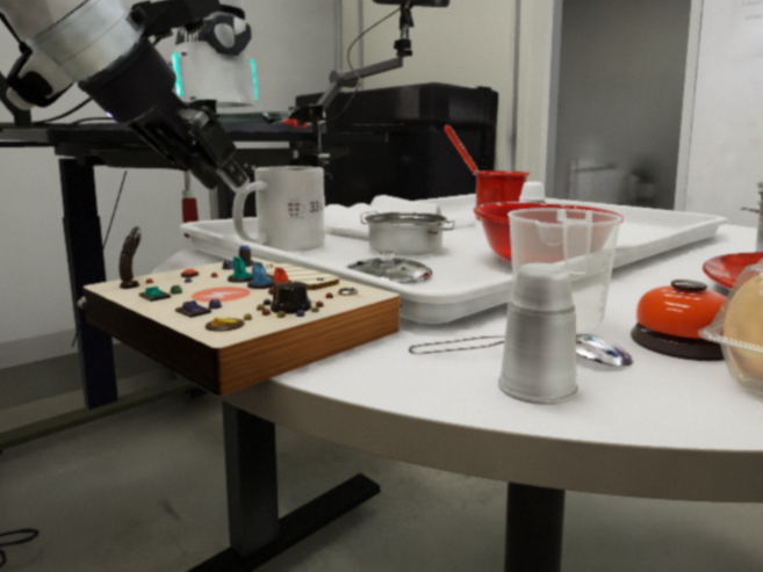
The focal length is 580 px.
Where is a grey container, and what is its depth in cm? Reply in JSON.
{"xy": [546, 302], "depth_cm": 30.9}
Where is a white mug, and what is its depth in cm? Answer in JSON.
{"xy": [303, 229], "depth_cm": 68.4}
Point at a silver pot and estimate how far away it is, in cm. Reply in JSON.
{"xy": [402, 240], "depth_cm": 66.2}
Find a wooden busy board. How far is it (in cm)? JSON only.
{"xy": [261, 312], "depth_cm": 37.4}
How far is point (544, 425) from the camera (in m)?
0.291
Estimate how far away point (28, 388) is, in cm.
201.1
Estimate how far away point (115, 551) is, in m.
1.230
